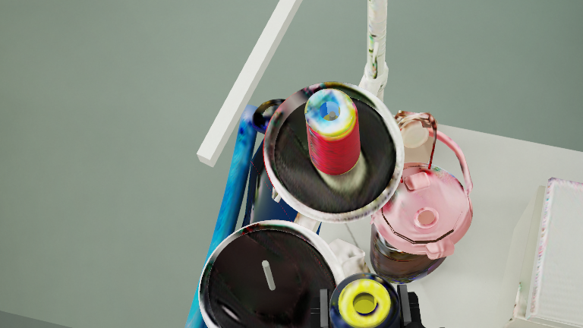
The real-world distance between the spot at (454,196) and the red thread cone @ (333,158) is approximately 8 inches.
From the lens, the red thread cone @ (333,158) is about 33 inches away.
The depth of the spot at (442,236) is 38 inches.
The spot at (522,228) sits 40 inches from the camera.
